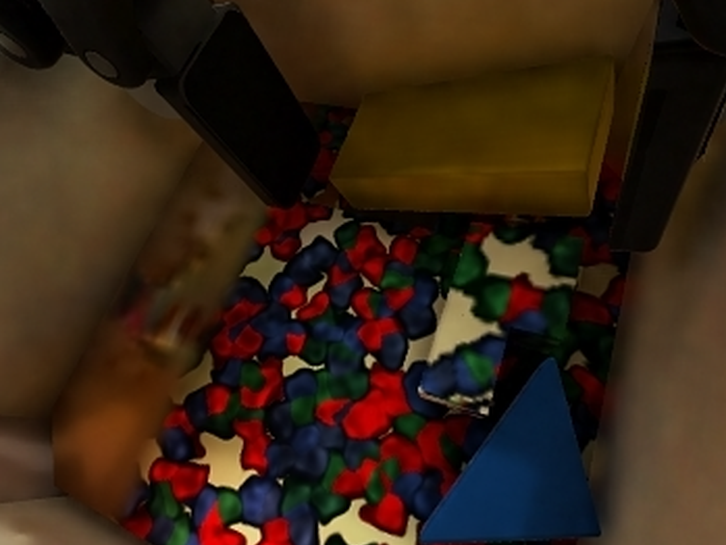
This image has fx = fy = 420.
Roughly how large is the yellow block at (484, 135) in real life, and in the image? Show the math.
Actual size ≈ 5.9 cm
Edges: (347, 135), (607, 135)
Size in pixels = 607 - 347 = 260 px
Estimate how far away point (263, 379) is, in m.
0.098
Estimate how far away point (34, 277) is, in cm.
9.6
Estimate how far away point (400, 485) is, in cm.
8.4
